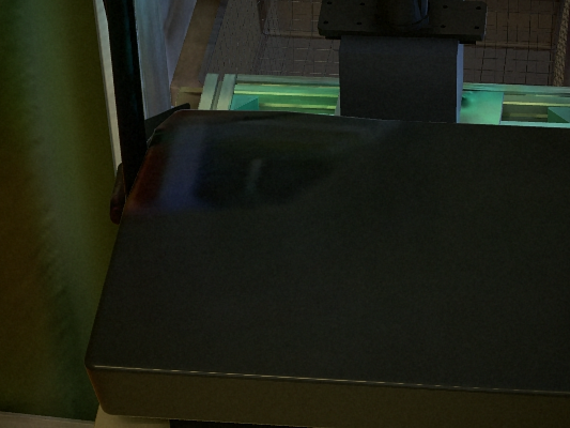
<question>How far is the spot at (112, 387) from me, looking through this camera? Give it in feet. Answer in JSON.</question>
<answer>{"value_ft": 7.6}</answer>
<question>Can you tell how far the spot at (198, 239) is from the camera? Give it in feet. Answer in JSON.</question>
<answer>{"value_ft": 8.0}</answer>
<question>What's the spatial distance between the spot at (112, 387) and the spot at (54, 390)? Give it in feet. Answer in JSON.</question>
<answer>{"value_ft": 3.8}</answer>
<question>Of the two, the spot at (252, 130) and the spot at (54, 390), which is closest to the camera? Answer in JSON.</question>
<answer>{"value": "spot at (252, 130)"}</answer>
